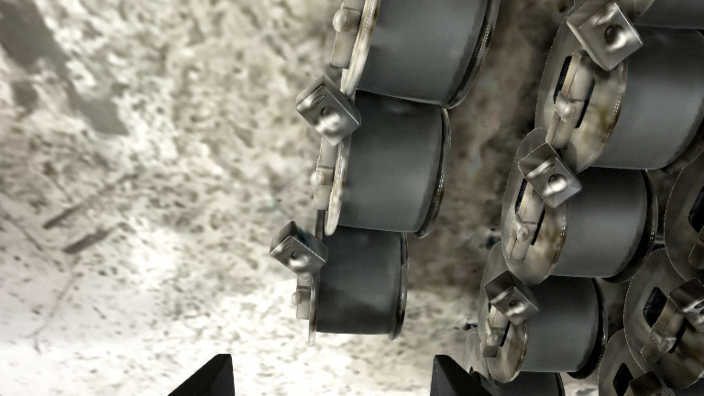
What's the left-right separation from the fingertips to the spot at (628, 258)? [centimeters] Round it.
Answer:
6 cm to the right to line up with the spot at (628, 258).
Determine whether the spot at (430, 162) is within 12 cm of the end-effector fingertips.
Answer:
Yes.
Measure the sideways offset of the spot at (659, 88) from the jaws. [centimeters] Round it.
Answer:
Close to 6 cm to the right.
Distance the end effector must still advance to come level with the spot at (628, 258)? [centimeters] Round it.
Answer:
1 cm more.
